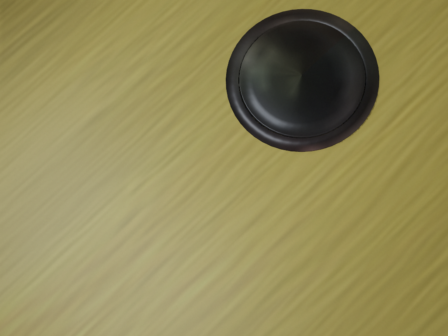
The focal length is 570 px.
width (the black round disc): 0.060 m.
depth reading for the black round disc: 0.226 m.
